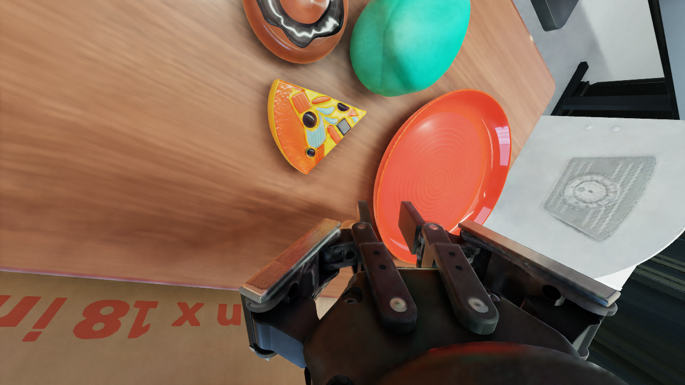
Side offset from my fingertips to the point at (283, 164) (cm)?
7.5cm to the left.
Which way in the onboard image, up or down, gets the tool pointing at the point at (261, 128)?
Up.
How far does the hand need to go straight ahead to be even with the point at (261, 128) (cm)?
Approx. 0.8cm.
What about the point at (531, 156), within 20cm of the jaw tips?
Nope.
Determine whether the point at (261, 128) is positioned to the right of the gripper in the frame.
Nope.
What forward advance puts the fingertips level with the point at (283, 164) (cm)?
Approx. 1.3cm.
To point my fingers straight at the point at (283, 164), up or down in my image?
Up.
